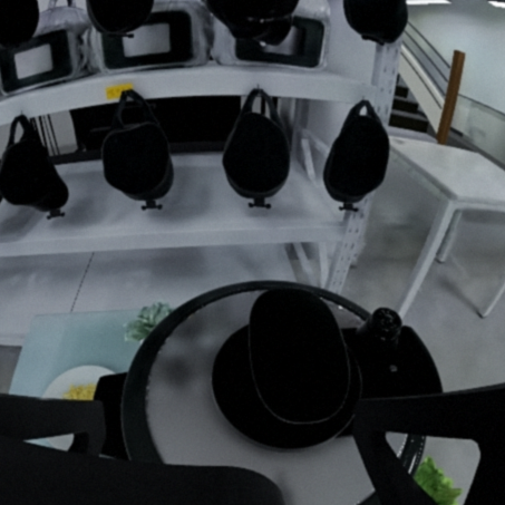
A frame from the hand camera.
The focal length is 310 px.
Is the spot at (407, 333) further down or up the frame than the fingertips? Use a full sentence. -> The spot at (407, 333) is further up in the frame.
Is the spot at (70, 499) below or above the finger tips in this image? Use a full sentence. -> In the image, the spot at (70, 499) is below the finger tips.
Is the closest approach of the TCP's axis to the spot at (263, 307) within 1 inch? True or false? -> False
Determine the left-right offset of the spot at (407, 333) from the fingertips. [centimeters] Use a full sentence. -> I need to move sideways to line up with the spot at (407, 333), and the move is 14.9 centimeters to the right.
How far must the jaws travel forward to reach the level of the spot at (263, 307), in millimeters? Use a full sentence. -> The spot at (263, 307) lies ahead of the gripper tips, along the gripper axis, by 102 millimeters.
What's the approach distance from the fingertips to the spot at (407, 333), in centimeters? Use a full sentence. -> Depth-wise, along the approach, the spot at (407, 333) lies in front of the fingers by 12.6 centimeters.
